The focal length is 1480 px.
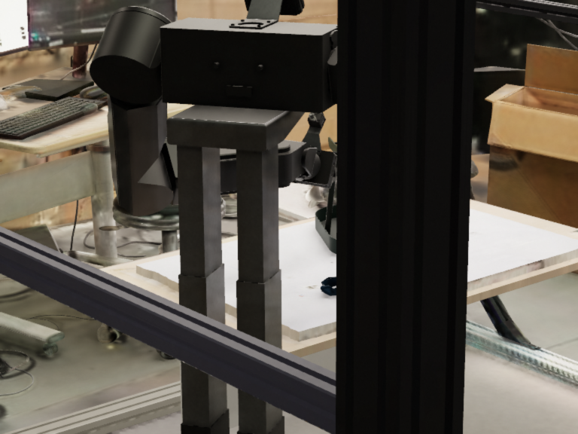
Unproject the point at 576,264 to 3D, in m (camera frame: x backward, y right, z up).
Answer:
(-3.002, 0.582, -0.097)

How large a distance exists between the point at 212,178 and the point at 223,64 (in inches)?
6.77

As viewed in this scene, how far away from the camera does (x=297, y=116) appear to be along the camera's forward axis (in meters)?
2.261

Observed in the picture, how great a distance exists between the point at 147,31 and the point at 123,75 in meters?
0.080

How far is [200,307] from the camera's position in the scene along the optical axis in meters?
2.253

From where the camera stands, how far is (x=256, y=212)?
2182 millimetres

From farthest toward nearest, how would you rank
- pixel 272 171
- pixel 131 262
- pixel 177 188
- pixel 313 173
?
pixel 131 262
pixel 313 173
pixel 177 188
pixel 272 171

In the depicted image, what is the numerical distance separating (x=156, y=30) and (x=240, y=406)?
59.7cm

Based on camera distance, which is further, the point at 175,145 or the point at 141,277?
the point at 141,277

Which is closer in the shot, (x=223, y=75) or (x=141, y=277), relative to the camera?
(x=223, y=75)

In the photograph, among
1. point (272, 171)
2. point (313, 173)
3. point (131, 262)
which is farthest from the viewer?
point (131, 262)

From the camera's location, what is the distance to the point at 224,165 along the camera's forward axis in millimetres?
2667

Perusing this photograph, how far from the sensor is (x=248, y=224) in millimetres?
2192

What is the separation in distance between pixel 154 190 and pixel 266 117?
1.625ft

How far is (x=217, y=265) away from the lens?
228.3 cm

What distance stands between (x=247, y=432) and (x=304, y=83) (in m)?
0.543

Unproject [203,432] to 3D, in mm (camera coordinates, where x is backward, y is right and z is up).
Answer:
(-2308, -133, -335)

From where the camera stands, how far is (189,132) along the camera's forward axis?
2172mm

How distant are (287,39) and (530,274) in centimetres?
96.1

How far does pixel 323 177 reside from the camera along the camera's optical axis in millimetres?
2838

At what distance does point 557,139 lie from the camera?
4.738 metres

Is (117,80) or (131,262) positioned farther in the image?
(131,262)

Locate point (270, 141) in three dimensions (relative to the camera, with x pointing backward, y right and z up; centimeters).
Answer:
(-215.3, -2.7, 11.0)
